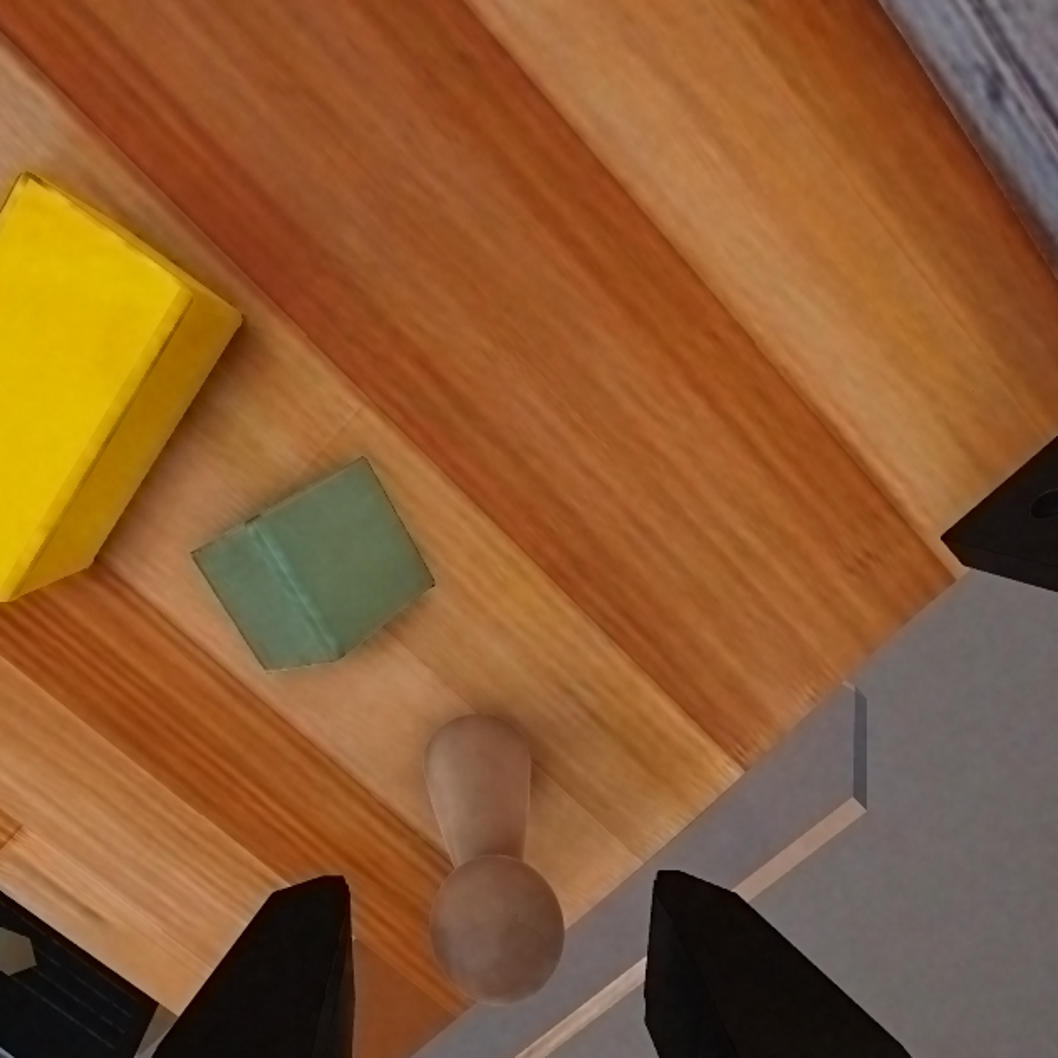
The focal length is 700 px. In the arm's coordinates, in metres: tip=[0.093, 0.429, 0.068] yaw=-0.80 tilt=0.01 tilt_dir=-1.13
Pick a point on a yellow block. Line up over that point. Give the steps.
Yellow block: at (113, 379)
Where the gripper would land: (479, 767)
Offset right in the picture: about -0.058 m
Offset up in the picture: about 0.080 m
Picture right, in the arm's axes = (cos(yaw), sin(yaw)) = (cos(-0.80), sin(-0.80)) = (0.697, -0.717)
Picture up, in the arm's axes = (-sin(yaw), cos(yaw)) = (0.717, 0.697)
Move = offset right * picture right + offset up * picture up = -0.058 * (0.697, -0.717) + 0.080 * (0.717, 0.697) = (0.017, 0.097) m
Goal = tip + move = (0.093, 0.429) + (0.017, 0.097) = (0.110, 0.526) m
Distance to move = sqrt(0.017^2 + 0.097^2) = 0.098 m
Already lined up (within 0.02 m)? 0.098 >= 0.02, so no
